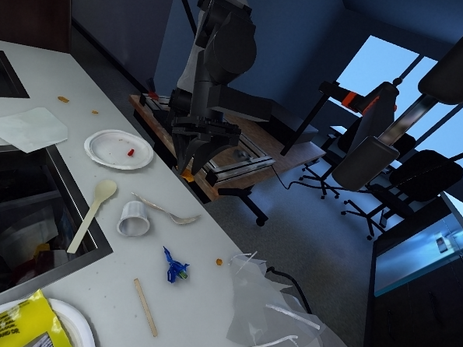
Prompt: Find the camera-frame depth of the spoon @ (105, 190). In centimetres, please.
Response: ~39 cm

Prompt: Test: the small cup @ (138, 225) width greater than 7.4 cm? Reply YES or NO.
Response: NO

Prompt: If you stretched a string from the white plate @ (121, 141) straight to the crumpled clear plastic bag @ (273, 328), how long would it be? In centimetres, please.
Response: ~50 cm

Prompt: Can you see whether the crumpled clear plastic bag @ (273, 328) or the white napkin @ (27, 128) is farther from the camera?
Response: The white napkin

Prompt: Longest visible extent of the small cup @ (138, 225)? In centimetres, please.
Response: ~6 cm

